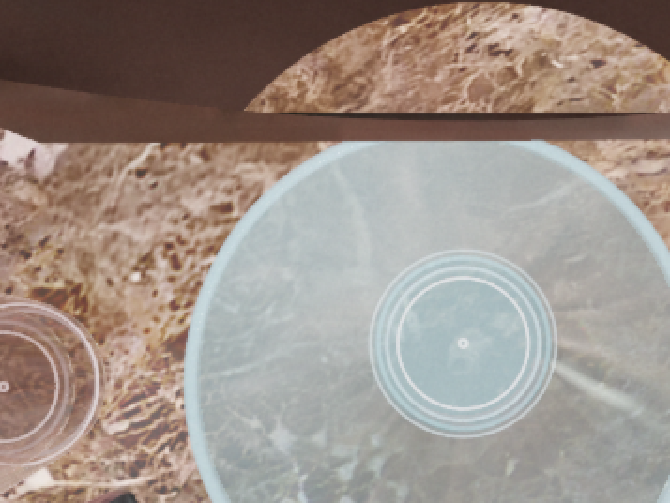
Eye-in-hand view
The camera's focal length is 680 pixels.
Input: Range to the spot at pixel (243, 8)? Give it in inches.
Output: Looks like 0.7 inches.
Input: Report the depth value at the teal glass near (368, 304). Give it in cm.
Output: 19.6 centimeters, roughly.
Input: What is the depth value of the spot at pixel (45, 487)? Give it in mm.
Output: It's roughly 238 millimeters from the lens.
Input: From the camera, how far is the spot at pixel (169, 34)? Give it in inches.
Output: The spot at pixel (169, 34) sits about 0.7 inches away.
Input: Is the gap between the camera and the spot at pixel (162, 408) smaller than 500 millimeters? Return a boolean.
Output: True
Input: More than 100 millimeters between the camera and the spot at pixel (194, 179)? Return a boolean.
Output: True
